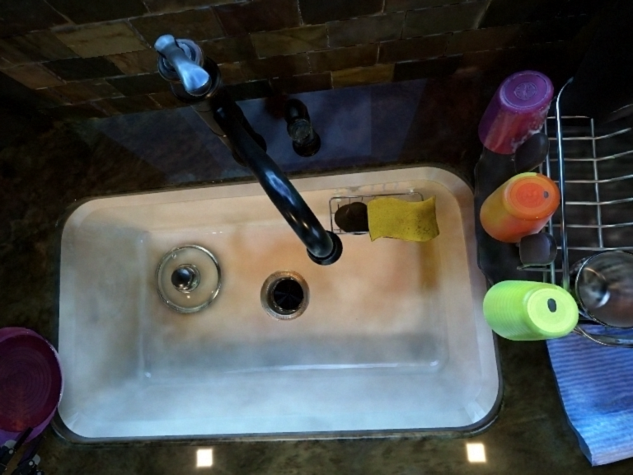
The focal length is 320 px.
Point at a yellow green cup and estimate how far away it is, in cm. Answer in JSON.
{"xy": [526, 317], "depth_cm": 34.3}
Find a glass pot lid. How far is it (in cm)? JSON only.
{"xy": [189, 290], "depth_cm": 72.4}
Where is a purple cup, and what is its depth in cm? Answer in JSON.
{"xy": [506, 130], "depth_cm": 39.8}
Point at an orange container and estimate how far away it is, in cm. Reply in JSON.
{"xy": [517, 203], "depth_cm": 36.2}
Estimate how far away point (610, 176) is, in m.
0.459
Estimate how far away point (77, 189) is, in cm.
57.4
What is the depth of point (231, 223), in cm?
74.7
